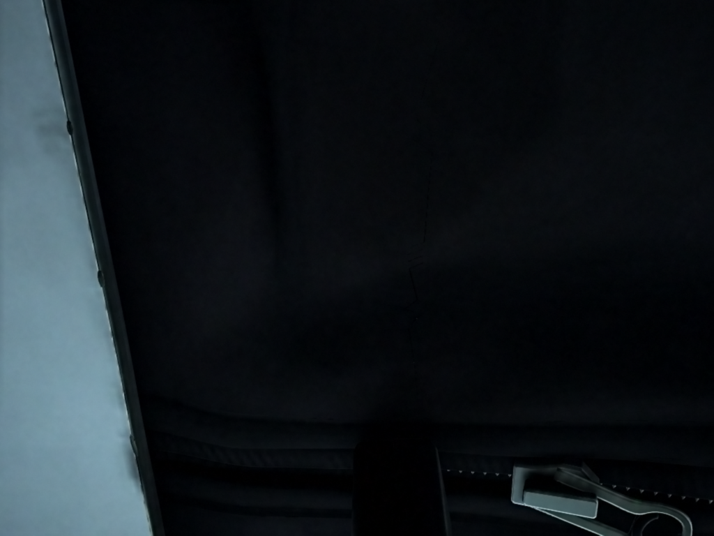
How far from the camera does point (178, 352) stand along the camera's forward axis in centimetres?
12.7

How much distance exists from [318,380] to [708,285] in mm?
62

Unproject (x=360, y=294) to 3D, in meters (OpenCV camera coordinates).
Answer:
(0.000, 0.004, 0.126)

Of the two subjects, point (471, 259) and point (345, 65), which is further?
point (471, 259)

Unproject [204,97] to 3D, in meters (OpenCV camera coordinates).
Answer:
(-0.021, -0.023, 0.111)

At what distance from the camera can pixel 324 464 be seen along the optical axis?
5.41 inches

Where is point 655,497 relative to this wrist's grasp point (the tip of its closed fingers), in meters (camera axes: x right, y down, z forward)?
(0.045, 0.004, 0.006)

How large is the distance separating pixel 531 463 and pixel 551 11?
0.233 ft

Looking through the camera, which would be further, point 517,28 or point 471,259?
point 471,259

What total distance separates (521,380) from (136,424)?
5.9 centimetres

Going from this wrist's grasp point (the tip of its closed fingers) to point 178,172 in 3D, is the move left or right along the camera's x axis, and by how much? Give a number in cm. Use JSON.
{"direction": "left", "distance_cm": 3.1}

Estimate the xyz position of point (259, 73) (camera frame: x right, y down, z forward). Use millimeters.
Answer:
(-13, -27, 112)

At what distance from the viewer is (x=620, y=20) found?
0.315 feet

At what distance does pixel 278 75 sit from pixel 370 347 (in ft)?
0.143

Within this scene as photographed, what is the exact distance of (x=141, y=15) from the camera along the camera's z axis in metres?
0.106

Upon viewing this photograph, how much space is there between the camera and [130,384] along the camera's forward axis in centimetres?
12.1

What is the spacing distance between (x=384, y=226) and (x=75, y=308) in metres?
0.043

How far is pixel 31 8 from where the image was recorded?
90 mm

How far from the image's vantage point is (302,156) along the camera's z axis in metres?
0.110

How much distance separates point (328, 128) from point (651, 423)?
66 mm

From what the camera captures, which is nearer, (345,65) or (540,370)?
(345,65)

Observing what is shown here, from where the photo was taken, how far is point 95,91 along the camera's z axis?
0.108 meters

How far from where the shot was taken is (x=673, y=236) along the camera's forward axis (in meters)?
0.123

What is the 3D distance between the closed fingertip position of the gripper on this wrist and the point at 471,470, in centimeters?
1.4
